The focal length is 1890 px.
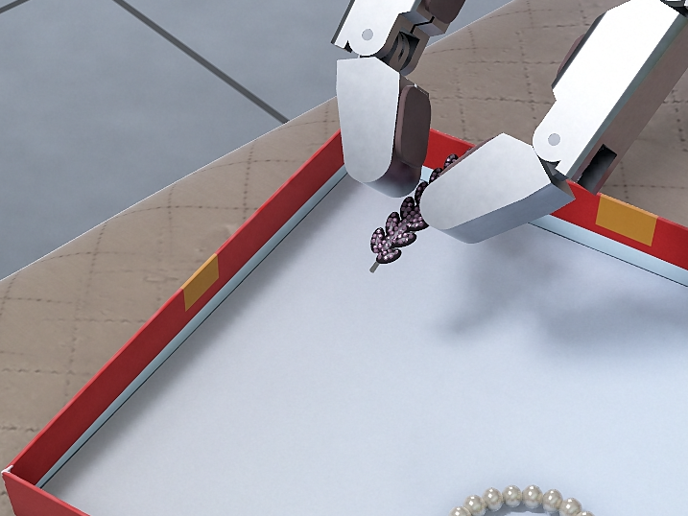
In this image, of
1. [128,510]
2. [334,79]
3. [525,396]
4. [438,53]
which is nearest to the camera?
[128,510]

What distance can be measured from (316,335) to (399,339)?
3.6 cm

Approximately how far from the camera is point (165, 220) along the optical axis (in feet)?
2.868

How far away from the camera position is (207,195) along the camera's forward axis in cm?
88.7

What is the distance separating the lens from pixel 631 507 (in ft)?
2.456

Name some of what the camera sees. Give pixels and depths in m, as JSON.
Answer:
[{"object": "white pearl bracelet", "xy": [487, 499], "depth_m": 0.740}]

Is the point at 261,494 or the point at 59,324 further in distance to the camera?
the point at 59,324

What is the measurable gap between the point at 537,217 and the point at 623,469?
10.7 cm

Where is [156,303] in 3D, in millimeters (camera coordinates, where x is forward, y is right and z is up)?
(833, -82, -20)

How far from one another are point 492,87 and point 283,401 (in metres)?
0.242

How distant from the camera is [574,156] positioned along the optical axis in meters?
0.727

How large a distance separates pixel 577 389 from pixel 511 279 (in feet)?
0.231

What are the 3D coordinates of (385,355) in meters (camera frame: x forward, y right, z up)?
(0.807, 0.018, -0.041)

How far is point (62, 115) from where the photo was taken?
1.551 metres

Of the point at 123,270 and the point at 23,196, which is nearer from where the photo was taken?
the point at 123,270

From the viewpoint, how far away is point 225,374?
31.34 inches

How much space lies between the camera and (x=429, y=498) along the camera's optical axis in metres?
0.750

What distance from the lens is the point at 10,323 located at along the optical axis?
0.824 metres
